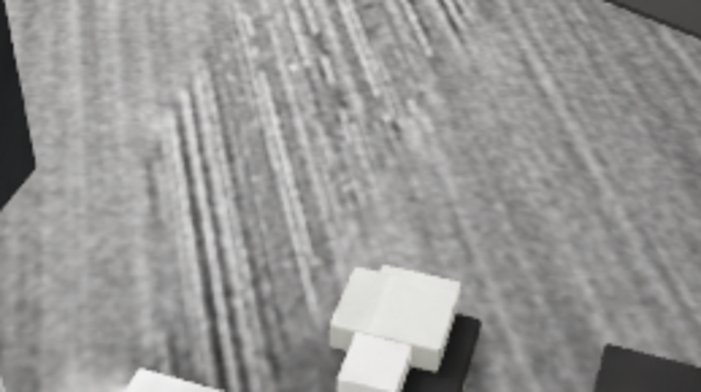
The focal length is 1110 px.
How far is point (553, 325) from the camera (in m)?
0.85
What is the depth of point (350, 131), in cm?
102.4
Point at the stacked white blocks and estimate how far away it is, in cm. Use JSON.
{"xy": [399, 350], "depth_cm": 76.6}
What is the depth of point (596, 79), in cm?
110.9
